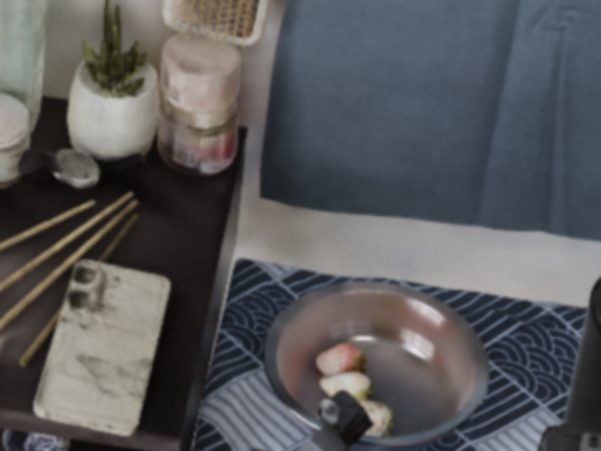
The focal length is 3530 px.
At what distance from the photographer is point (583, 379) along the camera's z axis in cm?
263.9

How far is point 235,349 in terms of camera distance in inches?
109.23

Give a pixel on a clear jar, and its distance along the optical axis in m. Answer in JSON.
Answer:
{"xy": [206, 109], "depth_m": 2.774}

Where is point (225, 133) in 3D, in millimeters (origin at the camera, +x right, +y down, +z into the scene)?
(-60, -73, 2800)

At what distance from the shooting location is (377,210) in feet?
9.540

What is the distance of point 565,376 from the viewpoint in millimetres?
2790

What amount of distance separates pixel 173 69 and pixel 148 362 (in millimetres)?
252

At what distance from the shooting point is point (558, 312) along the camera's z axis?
283.5cm

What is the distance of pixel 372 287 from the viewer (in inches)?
109.36

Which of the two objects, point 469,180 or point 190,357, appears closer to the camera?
point 190,357

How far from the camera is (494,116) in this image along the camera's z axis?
2826mm

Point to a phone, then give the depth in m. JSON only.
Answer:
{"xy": [84, 376], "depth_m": 2.626}

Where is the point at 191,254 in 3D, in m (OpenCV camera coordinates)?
(-0.085, 0.022, 2.753)

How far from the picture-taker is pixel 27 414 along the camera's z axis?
2.611 meters

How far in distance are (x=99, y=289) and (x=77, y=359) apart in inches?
3.08

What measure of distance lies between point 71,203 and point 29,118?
0.086 metres

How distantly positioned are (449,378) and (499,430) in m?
0.060
